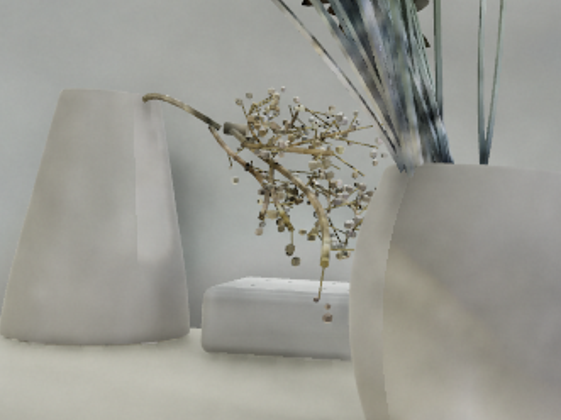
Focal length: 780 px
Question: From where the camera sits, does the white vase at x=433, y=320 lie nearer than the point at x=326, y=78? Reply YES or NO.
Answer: YES

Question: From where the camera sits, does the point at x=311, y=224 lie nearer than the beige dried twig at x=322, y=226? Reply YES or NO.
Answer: NO

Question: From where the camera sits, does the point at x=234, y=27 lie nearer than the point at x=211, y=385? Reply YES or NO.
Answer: NO

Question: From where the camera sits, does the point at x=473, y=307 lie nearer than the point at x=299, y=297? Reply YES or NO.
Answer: YES

